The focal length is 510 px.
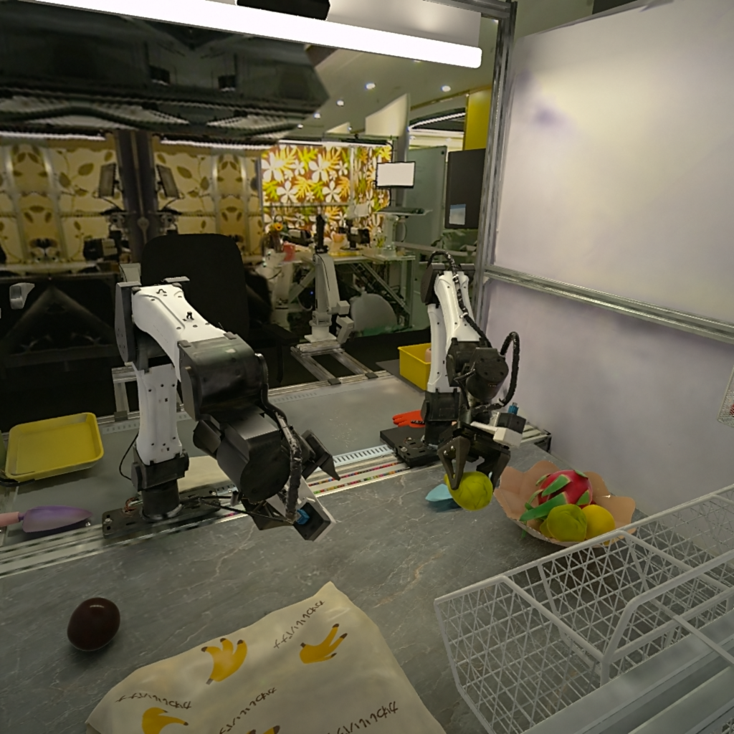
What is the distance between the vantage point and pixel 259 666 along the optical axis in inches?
24.17

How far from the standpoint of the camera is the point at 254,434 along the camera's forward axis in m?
0.496

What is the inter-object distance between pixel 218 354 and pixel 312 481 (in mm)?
604

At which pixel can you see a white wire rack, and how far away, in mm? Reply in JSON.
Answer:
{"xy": [694, 573], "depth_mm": 251}

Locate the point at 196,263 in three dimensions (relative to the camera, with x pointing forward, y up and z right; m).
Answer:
(2.311, 0.472, -0.779)

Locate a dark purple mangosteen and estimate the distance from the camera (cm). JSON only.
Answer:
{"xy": [97, 625], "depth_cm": 66.8}

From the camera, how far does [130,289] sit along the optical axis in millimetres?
663

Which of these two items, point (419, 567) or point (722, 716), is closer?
point (722, 716)

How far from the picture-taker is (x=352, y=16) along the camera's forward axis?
3.379ft

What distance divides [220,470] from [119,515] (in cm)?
21.3

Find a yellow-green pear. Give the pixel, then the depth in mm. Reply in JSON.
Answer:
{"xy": [473, 484], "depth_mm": 780}

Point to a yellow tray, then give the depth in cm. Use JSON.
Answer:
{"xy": [59, 444], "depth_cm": 117.9}

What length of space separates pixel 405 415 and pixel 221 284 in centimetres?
140.7

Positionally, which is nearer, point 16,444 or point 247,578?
point 247,578

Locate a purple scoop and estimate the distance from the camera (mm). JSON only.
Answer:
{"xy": [33, 517], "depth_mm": 909}

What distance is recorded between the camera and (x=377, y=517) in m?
0.971

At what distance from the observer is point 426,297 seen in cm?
110.5

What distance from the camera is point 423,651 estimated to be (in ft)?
2.286

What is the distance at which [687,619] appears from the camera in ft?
0.891

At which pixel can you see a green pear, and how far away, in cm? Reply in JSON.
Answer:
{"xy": [575, 523], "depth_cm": 84.5}

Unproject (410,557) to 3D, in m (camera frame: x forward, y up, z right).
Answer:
(0.870, -0.326, 0.074)

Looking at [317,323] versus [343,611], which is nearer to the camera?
[343,611]

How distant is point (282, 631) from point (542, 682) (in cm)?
34.4
